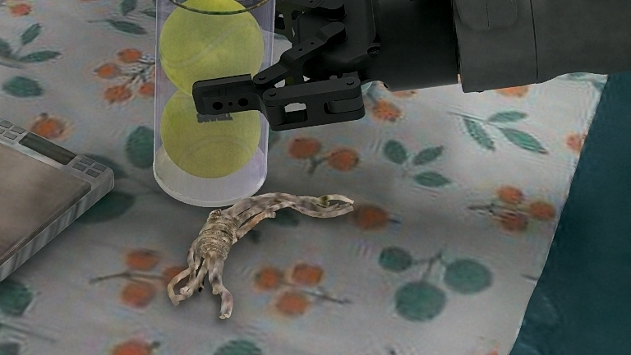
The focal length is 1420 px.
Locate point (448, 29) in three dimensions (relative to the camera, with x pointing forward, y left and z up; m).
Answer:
(0.864, -0.081, 0.090)

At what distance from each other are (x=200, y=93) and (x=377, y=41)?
0.375 feet

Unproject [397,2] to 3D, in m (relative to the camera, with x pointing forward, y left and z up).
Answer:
(0.869, -0.050, 0.107)

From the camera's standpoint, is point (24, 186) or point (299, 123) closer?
point (299, 123)

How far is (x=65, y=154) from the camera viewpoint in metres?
0.958

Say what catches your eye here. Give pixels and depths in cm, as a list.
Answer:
- beige knotted rope (214, 250): 89.6 cm

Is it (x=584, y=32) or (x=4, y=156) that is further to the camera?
(x=4, y=156)

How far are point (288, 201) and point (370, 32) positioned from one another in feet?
0.430

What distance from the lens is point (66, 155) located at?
0.957 m

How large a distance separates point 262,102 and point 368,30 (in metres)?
0.086

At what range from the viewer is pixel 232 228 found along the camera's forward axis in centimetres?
91.3

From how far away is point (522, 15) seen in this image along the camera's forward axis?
853 mm

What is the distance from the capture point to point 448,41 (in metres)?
0.866

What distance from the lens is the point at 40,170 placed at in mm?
937

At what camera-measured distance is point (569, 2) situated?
851 mm

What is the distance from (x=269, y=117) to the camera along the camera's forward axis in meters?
0.860

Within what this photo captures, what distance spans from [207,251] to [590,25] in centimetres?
27.7
